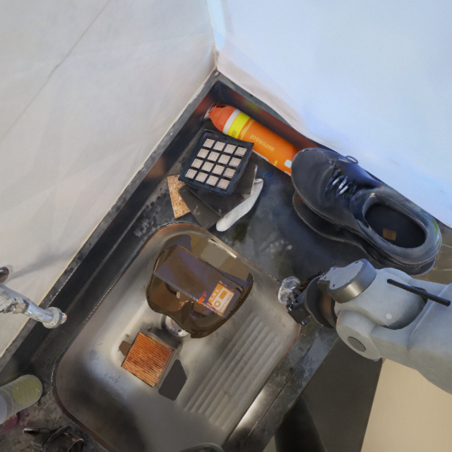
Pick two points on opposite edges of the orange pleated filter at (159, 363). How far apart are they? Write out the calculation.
True size ≈ 16.8 cm
Edges: (131, 344), (185, 381)
Apparent size = √((185 - 131)² + (381 - 344)²) = 65 px
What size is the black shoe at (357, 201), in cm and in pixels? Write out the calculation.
True size ≈ 28.3 cm
Edges: (294, 156), (436, 256)
Apparent size = √((436 - 294)² + (256 - 156)²) = 174 px
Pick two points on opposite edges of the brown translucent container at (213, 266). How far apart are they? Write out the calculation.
True size ≈ 24.3 cm
Edges: (156, 256), (235, 312)
Apparent size = √((235 - 156)² + (312 - 256)²) = 97 px
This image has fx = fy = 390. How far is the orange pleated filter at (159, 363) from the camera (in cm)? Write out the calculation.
Depth = focal length · true size / apparent size = 390 · 16.8 / 65 = 100.8 cm
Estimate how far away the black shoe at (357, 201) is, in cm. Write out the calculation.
Depth = focal length · true size / apparent size = 390 · 28.3 / 174 = 63.4 cm
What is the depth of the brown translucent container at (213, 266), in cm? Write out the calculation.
Depth = focal length · true size / apparent size = 390 · 24.3 / 97 = 97.7 cm
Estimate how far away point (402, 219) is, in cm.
66.2
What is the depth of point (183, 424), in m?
0.957
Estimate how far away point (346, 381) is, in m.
1.393
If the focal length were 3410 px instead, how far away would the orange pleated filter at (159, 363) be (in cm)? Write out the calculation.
Depth = focal length · true size / apparent size = 3410 · 16.8 / 65 = 881.4 cm
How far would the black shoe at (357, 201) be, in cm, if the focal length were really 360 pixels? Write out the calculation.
Depth = focal length · true size / apparent size = 360 · 28.3 / 174 = 58.6 cm
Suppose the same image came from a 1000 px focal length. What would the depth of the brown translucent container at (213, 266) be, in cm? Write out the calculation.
Depth = focal length · true size / apparent size = 1000 · 24.3 / 97 = 250.5 cm
